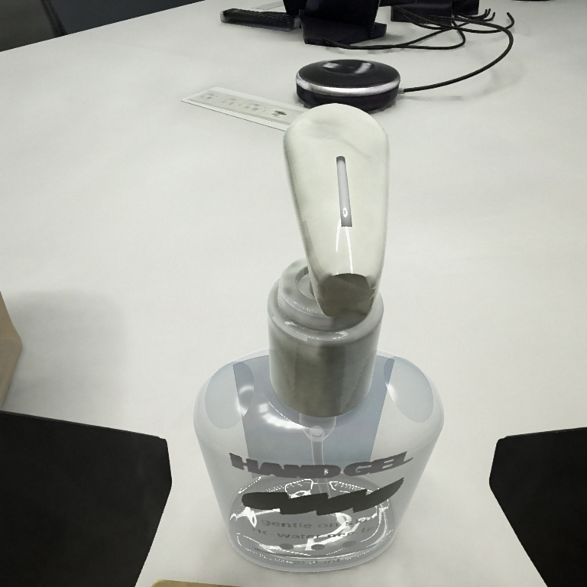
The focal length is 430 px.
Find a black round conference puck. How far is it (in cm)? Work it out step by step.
Position in the image: (348, 83)
Edges: (295, 79), (398, 88)
Size in the image = √((398 − 295)² + (88 − 79)²) = 103 px
True size ≈ 13.0 cm
Distance = focal length × true size ÷ size in the image = 430 × 13.0 ÷ 103 = 54.3 cm
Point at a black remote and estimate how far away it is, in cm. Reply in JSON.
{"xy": [227, 14], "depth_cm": 89.4}
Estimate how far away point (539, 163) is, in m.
0.432
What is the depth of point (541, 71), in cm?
64.9
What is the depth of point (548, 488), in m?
0.066
